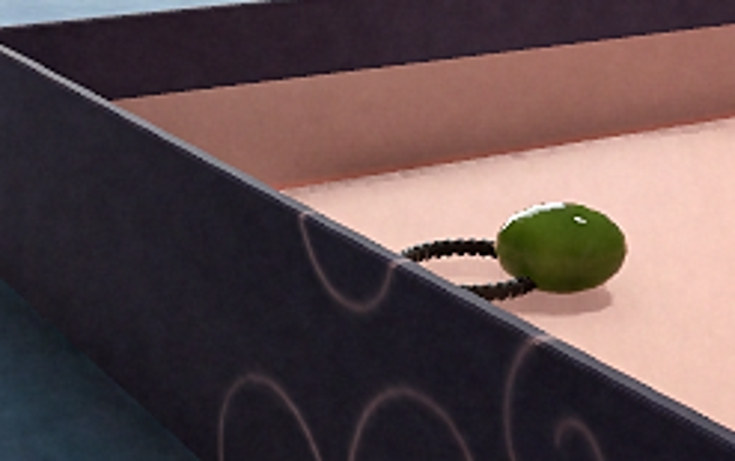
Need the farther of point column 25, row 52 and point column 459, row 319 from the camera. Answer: Point column 25, row 52.
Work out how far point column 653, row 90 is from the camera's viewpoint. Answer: 27.7 centimeters.
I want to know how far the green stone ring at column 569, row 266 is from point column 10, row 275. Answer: 6.9 centimeters.
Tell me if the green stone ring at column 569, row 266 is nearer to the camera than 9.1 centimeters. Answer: No.
